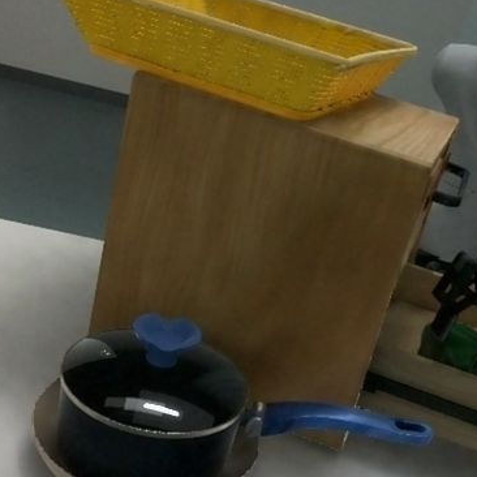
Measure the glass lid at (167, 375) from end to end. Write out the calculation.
Actual size: about 17.0 cm
Edges: (60, 375), (243, 375)
Size in pixels = 243 - 60 = 183 px
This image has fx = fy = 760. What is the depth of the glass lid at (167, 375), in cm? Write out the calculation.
Distance from the camera = focal length * actual size / size in pixels = 760 * 17.0 / 183 = 70.6 cm
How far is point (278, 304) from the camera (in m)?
0.792
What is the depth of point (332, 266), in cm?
76.5
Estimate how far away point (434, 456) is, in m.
0.868
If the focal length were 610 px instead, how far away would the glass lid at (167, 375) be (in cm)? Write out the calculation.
Distance from the camera = focal length * actual size / size in pixels = 610 * 17.0 / 183 = 56.7 cm
